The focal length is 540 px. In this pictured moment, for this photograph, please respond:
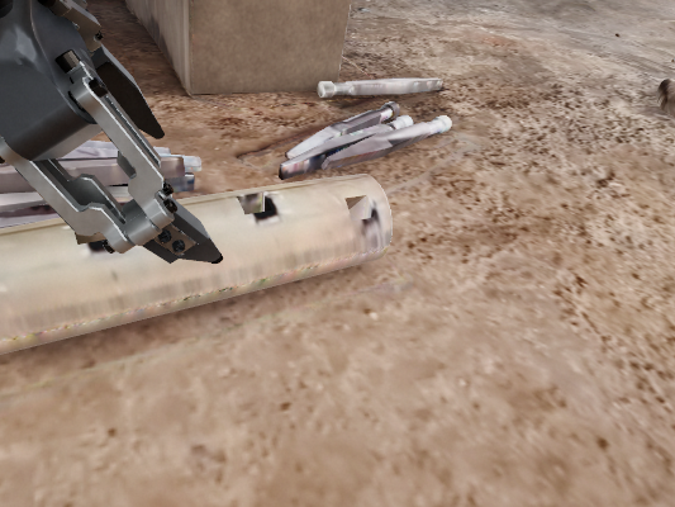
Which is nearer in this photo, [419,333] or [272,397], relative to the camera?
[272,397]

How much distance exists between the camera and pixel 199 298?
325 mm

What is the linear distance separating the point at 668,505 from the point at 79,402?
0.320 meters

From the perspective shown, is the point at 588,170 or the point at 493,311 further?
the point at 588,170

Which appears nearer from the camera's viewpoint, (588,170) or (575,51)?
(588,170)

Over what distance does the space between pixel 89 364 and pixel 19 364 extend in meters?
0.035

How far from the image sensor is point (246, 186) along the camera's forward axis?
19.02 inches

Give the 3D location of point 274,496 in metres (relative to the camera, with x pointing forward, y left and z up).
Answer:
(0.260, 0.030, -0.115)

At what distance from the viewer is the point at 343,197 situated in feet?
1.206

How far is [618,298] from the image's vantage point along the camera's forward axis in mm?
433

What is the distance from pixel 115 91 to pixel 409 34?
809 mm

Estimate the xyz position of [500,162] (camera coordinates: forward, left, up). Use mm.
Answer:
(613, -185, 103)

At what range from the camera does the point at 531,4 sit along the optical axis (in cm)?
124.0

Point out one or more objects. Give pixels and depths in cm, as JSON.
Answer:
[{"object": "grey tapered bar", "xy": [342, 128], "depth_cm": 57.2}]

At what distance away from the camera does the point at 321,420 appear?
0.297 meters

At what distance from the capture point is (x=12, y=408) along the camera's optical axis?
10.83 inches

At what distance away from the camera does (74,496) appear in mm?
246

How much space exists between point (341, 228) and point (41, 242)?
0.570 feet
